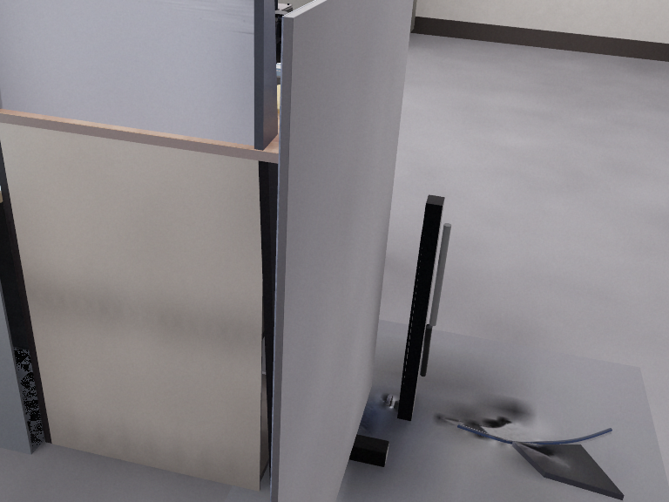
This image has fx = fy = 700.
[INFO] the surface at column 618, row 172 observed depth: 234 centimeters
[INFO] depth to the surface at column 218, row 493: 102 centimeters
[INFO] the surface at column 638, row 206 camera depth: 209 centimeters
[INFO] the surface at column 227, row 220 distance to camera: 84 centimeters
